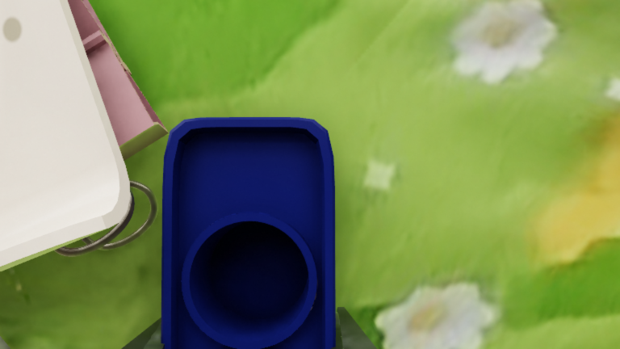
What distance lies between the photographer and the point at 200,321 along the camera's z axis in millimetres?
102

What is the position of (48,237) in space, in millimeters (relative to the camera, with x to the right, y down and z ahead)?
(-33, 8, 87)

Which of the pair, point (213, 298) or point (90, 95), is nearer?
point (90, 95)

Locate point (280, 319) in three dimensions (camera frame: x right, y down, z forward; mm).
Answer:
(-5, 24, 114)

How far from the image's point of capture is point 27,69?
0.329 feet

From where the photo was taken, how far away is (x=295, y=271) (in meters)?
0.121

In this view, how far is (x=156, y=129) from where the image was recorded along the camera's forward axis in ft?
0.393

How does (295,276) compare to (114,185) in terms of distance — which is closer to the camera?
(114,185)

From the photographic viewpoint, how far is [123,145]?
0.381 feet

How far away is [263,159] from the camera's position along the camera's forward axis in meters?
0.105

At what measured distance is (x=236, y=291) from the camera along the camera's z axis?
0.397ft

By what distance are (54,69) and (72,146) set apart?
0.037 feet

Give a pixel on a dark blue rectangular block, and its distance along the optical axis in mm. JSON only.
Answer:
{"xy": [223, 240], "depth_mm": 121}

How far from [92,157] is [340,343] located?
0.045 metres

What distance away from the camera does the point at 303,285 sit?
0.121 m
